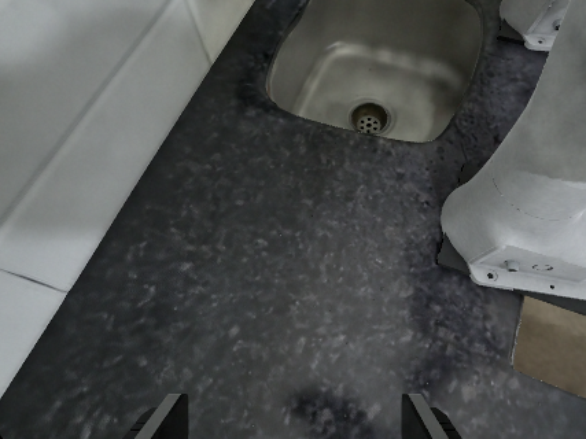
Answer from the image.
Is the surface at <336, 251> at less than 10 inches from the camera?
no
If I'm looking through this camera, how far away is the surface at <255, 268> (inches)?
I'd estimate 21.4 inches.
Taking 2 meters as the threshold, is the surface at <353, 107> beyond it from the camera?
no
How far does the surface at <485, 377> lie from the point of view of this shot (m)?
0.463 meters.
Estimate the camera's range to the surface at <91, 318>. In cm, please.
It's 53.2 centimeters away.
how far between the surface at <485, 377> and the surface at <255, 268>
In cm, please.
Best guess: 32.9 centimeters.
